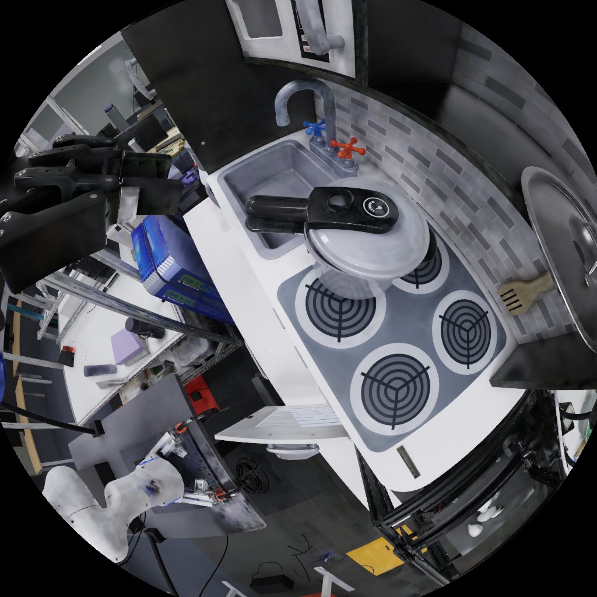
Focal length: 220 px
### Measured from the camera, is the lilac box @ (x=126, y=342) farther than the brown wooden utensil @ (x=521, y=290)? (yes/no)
Yes.

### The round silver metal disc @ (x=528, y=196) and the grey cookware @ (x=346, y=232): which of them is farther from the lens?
grey cookware

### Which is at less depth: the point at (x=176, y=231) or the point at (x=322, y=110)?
point at (x=322, y=110)

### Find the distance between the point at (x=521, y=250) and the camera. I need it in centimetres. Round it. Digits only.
16

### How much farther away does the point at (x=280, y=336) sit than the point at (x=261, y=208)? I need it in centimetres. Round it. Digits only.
60

